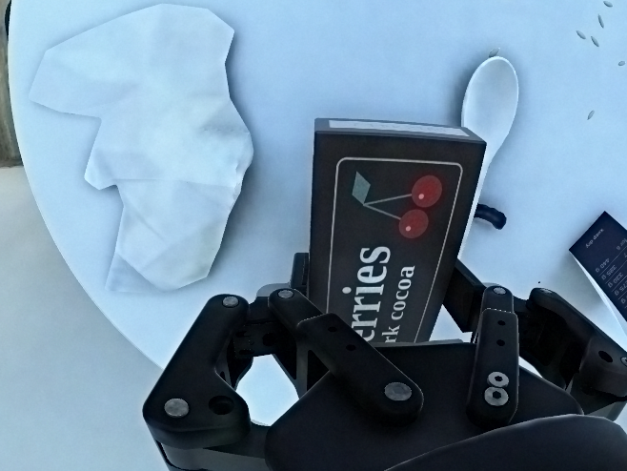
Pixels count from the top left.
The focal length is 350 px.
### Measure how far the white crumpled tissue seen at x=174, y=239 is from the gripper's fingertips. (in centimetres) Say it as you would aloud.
Eleven centimetres.

